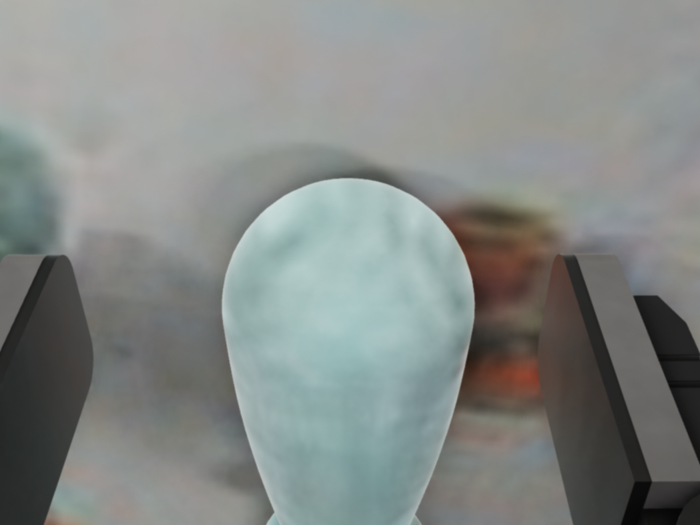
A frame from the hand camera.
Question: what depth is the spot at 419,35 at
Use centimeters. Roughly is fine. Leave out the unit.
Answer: 10

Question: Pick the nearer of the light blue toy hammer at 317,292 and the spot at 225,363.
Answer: light blue toy hammer at 317,292

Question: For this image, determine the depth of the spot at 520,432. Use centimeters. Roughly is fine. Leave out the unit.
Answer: 15

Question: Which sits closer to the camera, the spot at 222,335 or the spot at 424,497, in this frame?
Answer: spot at 222,335

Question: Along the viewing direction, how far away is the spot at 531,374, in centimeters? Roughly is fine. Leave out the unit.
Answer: 14

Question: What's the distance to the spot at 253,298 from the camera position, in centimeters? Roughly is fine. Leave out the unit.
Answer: 10

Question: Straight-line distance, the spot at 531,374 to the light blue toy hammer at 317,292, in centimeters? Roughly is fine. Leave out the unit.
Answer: 6

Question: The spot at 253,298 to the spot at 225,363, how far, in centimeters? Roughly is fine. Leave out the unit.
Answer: 4

